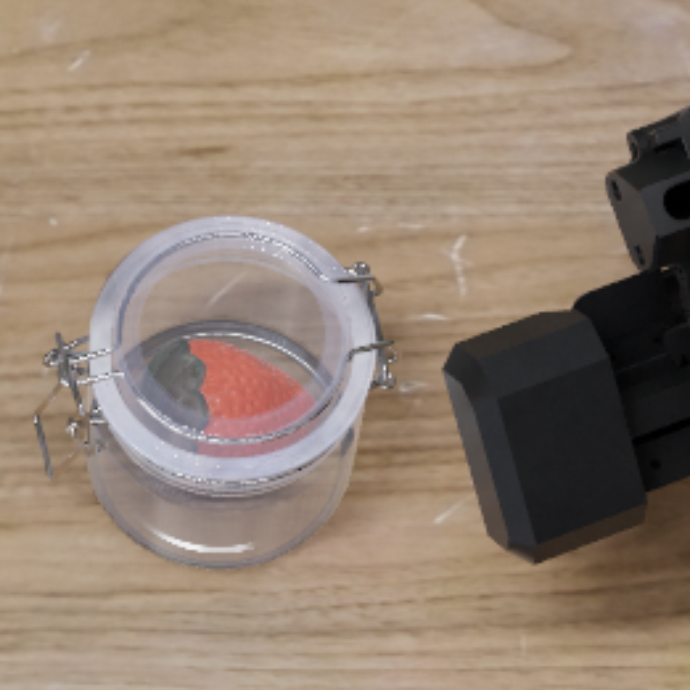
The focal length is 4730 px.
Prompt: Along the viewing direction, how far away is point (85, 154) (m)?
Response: 1.45

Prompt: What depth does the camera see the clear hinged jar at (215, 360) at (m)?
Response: 1.33

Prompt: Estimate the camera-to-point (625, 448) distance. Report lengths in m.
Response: 1.28

